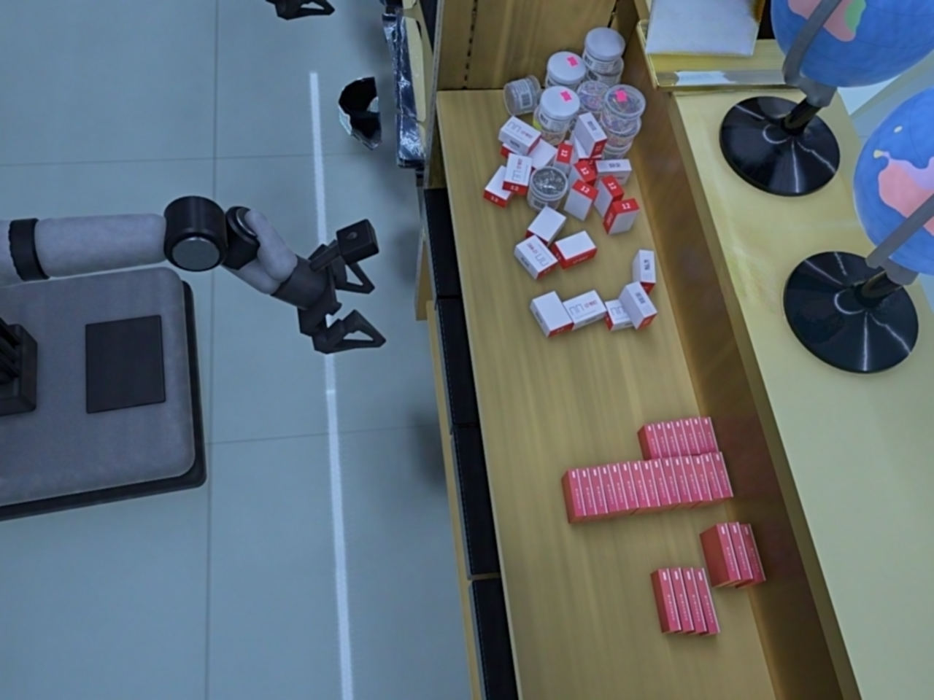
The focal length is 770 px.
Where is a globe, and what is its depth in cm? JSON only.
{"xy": [880, 321], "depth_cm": 69.3}
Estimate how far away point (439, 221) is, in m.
1.396
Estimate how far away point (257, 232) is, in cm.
85.6
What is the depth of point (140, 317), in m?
1.611
